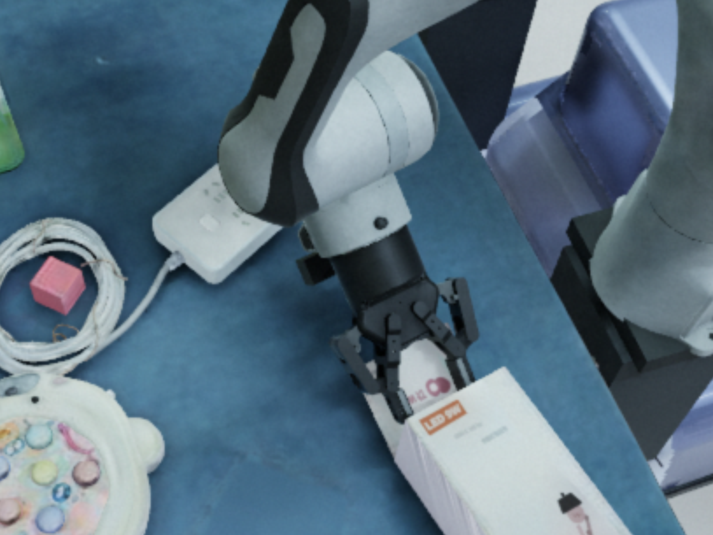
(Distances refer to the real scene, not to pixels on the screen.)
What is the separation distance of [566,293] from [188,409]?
416mm

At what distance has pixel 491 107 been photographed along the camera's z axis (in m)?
1.635

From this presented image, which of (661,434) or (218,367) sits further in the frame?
(661,434)

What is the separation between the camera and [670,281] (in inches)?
43.52

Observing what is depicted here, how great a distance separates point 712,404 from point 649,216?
1.776 feet

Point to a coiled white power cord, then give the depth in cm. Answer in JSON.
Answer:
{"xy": [2, 256], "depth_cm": 115.3}

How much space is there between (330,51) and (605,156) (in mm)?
720

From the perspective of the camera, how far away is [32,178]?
48.44 inches

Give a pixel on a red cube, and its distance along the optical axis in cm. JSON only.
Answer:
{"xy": [53, 278], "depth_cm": 113.2}

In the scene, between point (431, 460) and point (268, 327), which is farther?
point (268, 327)

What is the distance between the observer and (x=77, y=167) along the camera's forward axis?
1.241m

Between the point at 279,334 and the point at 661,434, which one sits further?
the point at 661,434

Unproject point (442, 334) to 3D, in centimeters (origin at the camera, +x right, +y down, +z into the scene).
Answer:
(7.6, 5.9, 106.9)

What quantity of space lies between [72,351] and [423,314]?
1.081 ft

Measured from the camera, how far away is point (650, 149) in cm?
133.2

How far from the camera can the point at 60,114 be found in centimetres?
127.6

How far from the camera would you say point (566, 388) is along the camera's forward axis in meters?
1.145

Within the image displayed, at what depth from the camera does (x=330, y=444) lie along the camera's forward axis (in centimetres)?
109.7

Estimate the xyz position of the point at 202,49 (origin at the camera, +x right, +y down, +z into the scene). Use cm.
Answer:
(-17.2, -24.2, 133.8)
